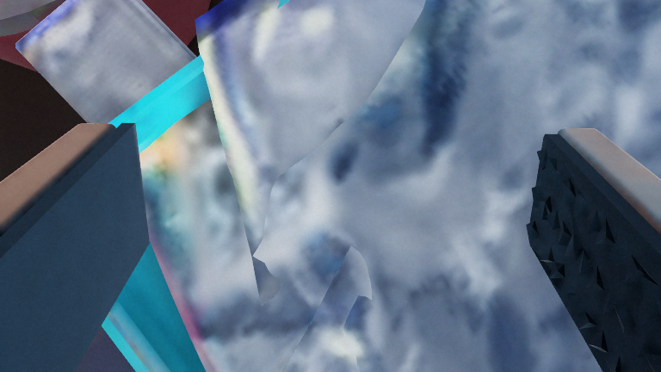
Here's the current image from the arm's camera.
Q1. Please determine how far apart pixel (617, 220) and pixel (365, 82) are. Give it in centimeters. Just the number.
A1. 8.1

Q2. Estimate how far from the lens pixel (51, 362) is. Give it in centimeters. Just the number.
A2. 6.7

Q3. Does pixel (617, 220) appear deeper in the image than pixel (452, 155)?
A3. no

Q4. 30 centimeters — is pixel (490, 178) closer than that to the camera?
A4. yes

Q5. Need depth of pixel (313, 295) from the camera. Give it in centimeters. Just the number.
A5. 14.1

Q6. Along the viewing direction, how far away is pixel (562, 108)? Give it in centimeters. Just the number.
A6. 13.6

